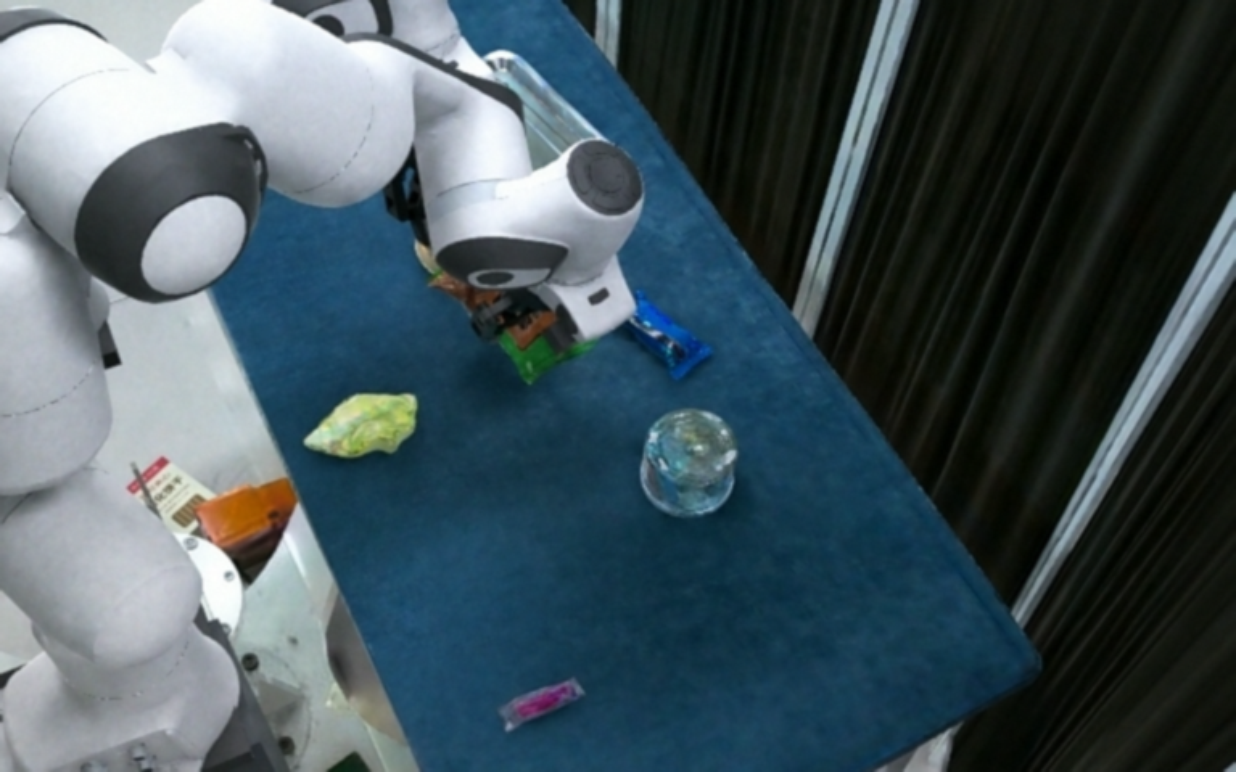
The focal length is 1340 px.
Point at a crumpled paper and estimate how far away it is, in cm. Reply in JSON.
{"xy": [358, 417], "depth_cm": 142.7}
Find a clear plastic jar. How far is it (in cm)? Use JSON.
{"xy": [683, 462], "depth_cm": 138.1}
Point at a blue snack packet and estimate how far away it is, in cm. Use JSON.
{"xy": [646, 320], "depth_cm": 152.6}
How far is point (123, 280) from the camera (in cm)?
74.3
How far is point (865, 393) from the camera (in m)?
1.761
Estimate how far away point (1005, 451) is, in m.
1.528
